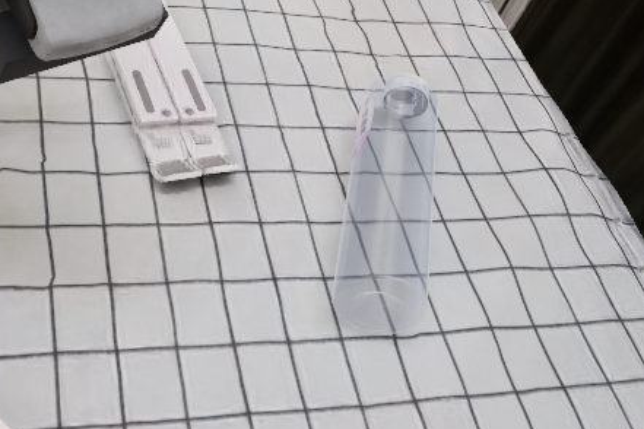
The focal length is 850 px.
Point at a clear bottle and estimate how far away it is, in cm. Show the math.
Pixel: (386, 292)
Endpoints: (346, 202), (431, 207)
Size in pixels = √((431 - 346)² + (207 - 202)²) = 85 px
Physical size ≈ 5.9 cm
Depth = focal length · physical size / size in pixels = 850 · 5.9 / 85 = 59.0 cm
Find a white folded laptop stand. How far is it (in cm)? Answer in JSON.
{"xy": [181, 120], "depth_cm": 65.3}
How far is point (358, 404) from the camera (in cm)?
54.2
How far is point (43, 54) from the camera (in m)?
0.388
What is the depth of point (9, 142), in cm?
61.8
